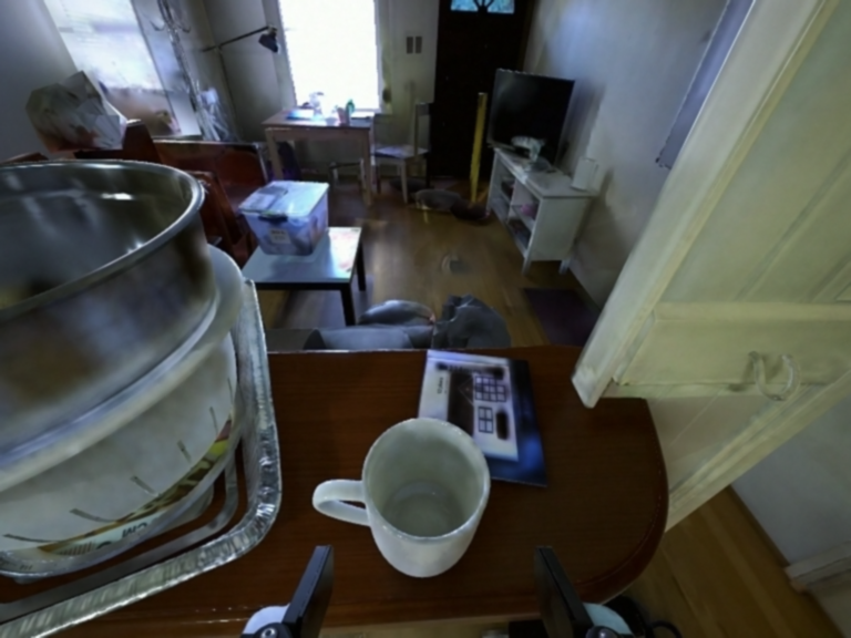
**Question:** left or right of the gripper, the foil tray @ x=53, y=561?
**Answer:** left

**Question:** left or right of the gripper, the white colander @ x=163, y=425?
**Answer:** left

**Question:** left or right of the gripper, the spot at pixel x=708, y=259?
**Answer:** right

**Question:** left or right of the gripper, the spot at pixel x=493, y=508?
**Answer:** right

**Question:** left or right of the gripper, the spot at pixel x=732, y=52?
**Answer:** right

**Question:** Hey, is the white mug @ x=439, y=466 within 30 centimeters of your fingertips right now? Yes or no?
**Answer:** yes

**Question:** Give me the range from the camera to the white colander. No need to be exact.
**Answer:** 22 centimeters

**Question:** Project the fingertip-to-foil tray @ x=53, y=561 vector onto the approach axis: how long is it? No need to be exact.
**Answer:** 8 centimeters

